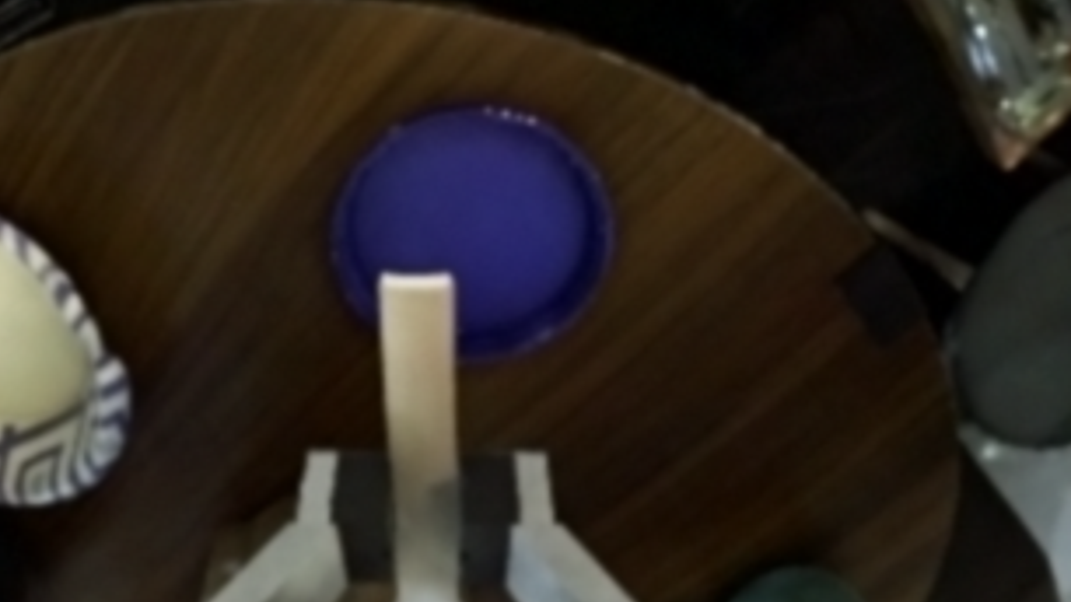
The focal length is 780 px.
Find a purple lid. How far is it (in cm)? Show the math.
Location: (481, 183)
Edge pixels: (347, 183), (603, 276)
Size in the image = √((603 - 347)² + (276 - 183)²) = 272 px
True size ≈ 9.4 cm
Distance from the camera = focal length · true size / size in the image = 780 · 9.4 / 272 = 27.0 cm
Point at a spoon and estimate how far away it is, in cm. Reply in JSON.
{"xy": [435, 537], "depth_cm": 14.0}
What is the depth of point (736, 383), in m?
0.316
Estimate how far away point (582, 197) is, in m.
0.267
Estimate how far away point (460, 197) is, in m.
0.266
